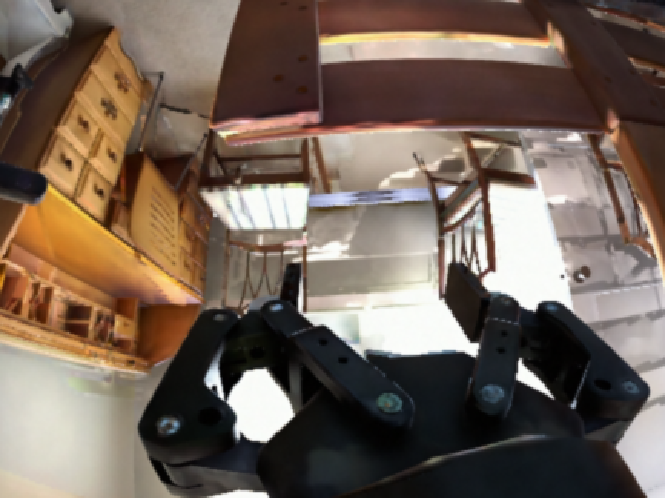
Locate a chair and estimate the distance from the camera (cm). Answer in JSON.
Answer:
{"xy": [228, 203], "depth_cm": 153.5}

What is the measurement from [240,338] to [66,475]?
77.50 inches

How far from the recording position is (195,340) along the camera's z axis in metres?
0.099

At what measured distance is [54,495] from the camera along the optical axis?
1.034 meters

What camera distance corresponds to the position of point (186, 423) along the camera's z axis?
0.069 metres

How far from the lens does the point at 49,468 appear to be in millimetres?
1072

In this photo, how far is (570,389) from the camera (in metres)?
0.101

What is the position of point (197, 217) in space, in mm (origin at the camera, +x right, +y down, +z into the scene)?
(-738, -175, 1861)

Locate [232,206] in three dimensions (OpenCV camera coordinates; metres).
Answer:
(-0.448, -0.191, 1.562)

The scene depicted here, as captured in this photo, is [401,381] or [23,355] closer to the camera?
[401,381]

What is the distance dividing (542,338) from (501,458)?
0.100 m

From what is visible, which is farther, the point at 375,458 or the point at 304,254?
the point at 304,254

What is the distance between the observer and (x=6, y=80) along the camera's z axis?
246 mm

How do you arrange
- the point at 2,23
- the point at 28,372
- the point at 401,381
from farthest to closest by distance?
the point at 28,372, the point at 2,23, the point at 401,381

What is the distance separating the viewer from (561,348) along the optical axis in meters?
0.113

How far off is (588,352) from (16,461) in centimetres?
183.5

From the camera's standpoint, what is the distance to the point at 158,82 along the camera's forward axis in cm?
133.1

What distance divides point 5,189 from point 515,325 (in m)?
0.410
